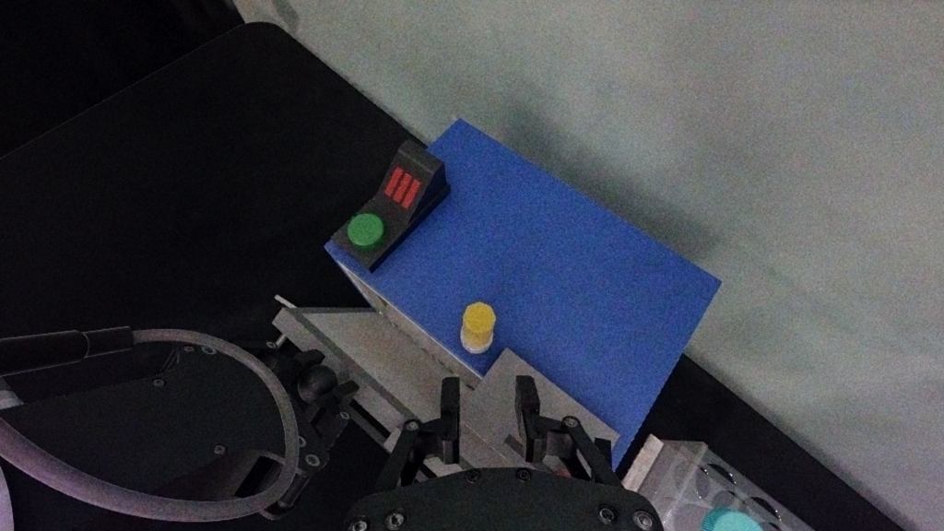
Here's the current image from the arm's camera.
<question>how far to strafe and how far to raise or lower to aim at the spot at pixel (x=743, y=423)
Reply in plain English.</question>
<answer>The end effector points straight at the spot at pixel (x=743, y=423) after shifting 263 mm to the right and 165 mm down.</answer>
<question>How much left-right adjustment before the fingers are lined up with the spot at pixel (x=554, y=395)? Reply in plain English.</question>
<answer>Centering the tool tip on the spot at pixel (x=554, y=395) calls for a sideways translation of 40 mm to the right.</answer>
<question>What is the depth value of the spot at pixel (x=554, y=395)? Reply in plain English.</question>
<answer>The spot at pixel (x=554, y=395) lies at roughly 218 mm from the camera.</answer>
<question>Looking at the image, how far left or right of the fingertips is the spot at pixel (x=490, y=390)? Reply in plain English.</question>
<answer>The side-to-side move that centers the gripper on the spot at pixel (x=490, y=390) is 4 mm to the right.</answer>
<question>From the tips of the fingers, how far forward along the approach axis is the spot at pixel (x=743, y=423)? Reply in plain English.</question>
<answer>The fingertips would draw level with the spot at pixel (x=743, y=423) after a forward move of 152 mm.</answer>
